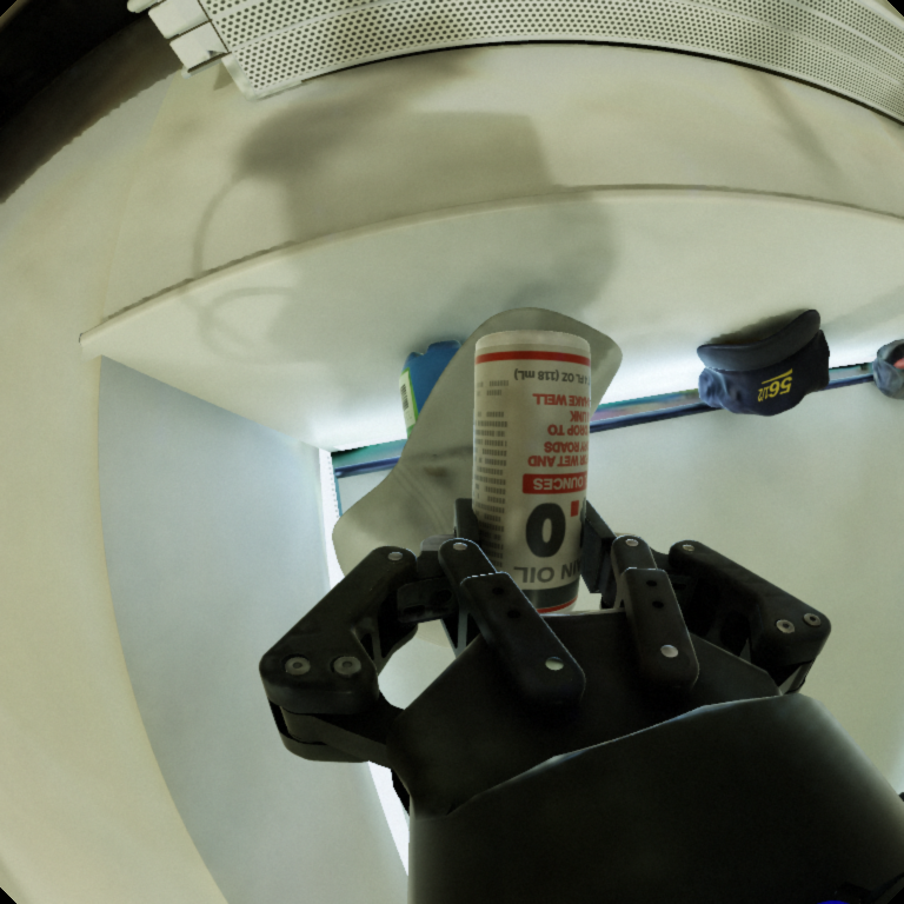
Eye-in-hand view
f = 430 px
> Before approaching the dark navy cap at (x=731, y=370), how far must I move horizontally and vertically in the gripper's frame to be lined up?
305 mm right, 45 mm up
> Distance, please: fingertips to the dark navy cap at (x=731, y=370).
approx 412 mm
